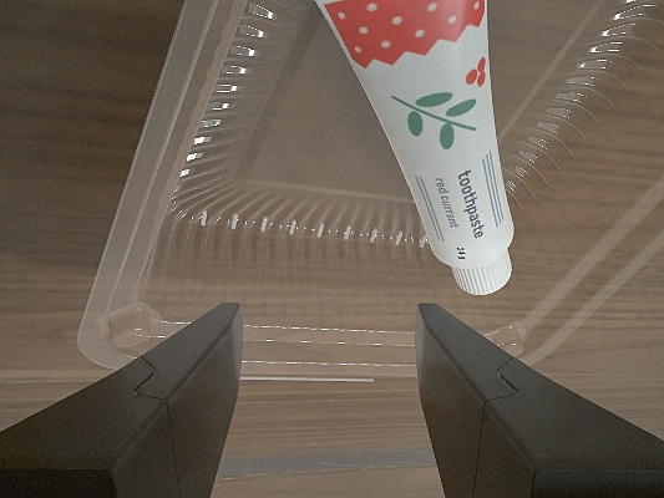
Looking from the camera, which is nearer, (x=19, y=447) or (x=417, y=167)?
(x=19, y=447)

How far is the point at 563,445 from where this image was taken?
0.106 m

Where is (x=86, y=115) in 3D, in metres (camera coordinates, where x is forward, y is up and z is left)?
(0.193, 0.031, 0.056)

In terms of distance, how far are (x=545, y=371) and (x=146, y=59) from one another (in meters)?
0.235

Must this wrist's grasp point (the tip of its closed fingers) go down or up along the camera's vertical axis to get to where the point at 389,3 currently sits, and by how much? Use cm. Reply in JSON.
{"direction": "up", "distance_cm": 6.4}

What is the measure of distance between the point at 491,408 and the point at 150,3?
10.9 cm

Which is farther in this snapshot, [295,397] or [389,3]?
[295,397]

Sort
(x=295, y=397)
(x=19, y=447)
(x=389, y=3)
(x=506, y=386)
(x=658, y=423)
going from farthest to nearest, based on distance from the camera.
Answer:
(x=658, y=423) → (x=295, y=397) → (x=389, y=3) → (x=506, y=386) → (x=19, y=447)

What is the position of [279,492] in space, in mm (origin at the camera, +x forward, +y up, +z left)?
(400, -115, 25)

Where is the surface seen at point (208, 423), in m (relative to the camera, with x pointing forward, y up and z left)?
(0.146, -0.030, 0.021)

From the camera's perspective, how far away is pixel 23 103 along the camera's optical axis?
18.7 centimetres

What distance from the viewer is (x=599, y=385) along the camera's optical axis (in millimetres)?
380

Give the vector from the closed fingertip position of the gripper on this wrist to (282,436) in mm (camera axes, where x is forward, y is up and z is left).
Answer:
(176, -64, 20)

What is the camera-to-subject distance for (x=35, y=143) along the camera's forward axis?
0.645 ft

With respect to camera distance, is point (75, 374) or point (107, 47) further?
point (75, 374)

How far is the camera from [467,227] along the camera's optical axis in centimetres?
21.5

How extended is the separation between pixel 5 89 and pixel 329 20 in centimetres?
7.1

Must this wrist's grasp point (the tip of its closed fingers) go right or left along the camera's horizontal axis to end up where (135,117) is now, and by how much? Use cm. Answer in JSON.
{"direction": "left", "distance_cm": 4.5}

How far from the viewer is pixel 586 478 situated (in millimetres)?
102

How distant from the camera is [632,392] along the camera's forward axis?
39.5cm

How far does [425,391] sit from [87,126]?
0.325 ft

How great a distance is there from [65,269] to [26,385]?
0.210 feet

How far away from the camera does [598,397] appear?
391 millimetres

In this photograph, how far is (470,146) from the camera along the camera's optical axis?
195mm

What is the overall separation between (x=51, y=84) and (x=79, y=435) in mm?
100

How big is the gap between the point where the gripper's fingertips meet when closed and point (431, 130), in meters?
0.049

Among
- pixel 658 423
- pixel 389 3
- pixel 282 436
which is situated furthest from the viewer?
pixel 658 423
